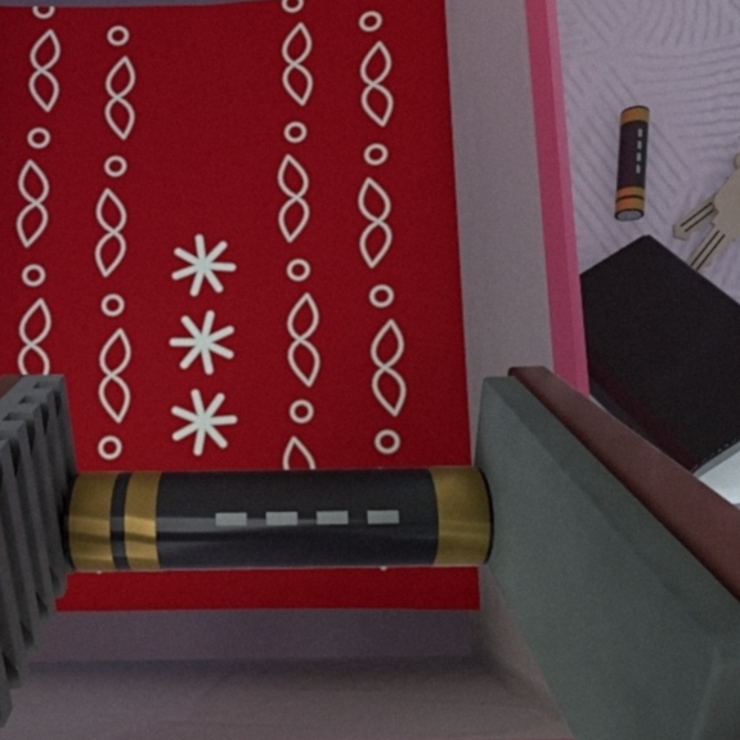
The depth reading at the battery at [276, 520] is 66 mm.
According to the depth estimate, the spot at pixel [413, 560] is 70 mm from the camera.
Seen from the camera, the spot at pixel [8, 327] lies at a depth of 241 mm.
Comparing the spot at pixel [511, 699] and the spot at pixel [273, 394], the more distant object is the spot at pixel [273, 394].
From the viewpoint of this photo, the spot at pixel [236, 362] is 251 mm away.
